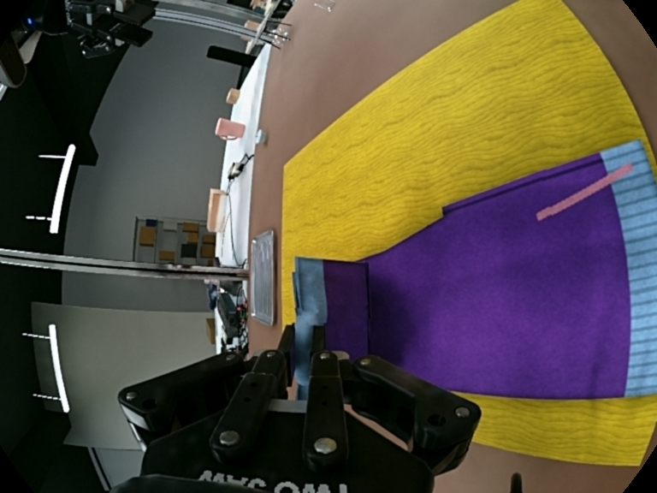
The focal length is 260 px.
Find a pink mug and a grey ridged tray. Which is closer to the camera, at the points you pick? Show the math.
Pink mug: at (238, 130), depth ≈ 114.9 cm
Grey ridged tray: at (259, 280), depth ≈ 76.9 cm
Comparison: 76.9 < 114.9
Closer to the camera: grey ridged tray
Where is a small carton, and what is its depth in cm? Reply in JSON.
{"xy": [218, 196], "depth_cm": 130.5}
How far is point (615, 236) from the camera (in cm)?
8.4
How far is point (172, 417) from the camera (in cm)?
6.9
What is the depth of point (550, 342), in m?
0.113
